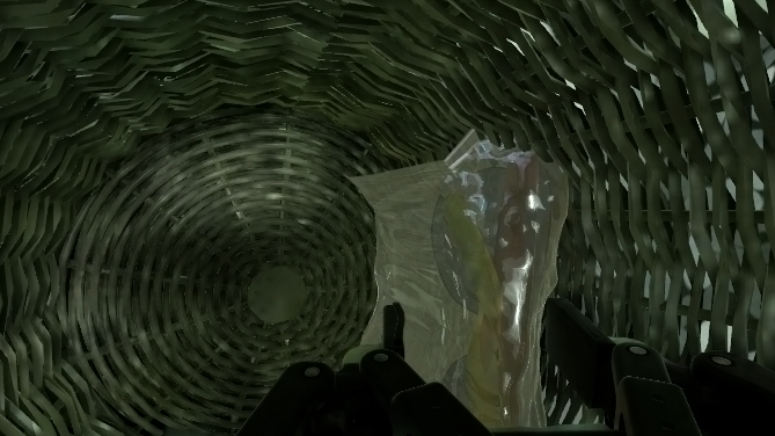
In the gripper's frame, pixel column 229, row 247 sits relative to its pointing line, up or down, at 1.8 cm up.
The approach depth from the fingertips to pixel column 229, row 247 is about 4.3 cm.
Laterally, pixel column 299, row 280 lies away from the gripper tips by 7.5 cm left.
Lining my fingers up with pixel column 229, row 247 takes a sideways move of 10.7 cm left.
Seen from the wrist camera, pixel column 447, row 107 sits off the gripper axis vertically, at 8.0 cm up.
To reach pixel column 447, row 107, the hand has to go left.
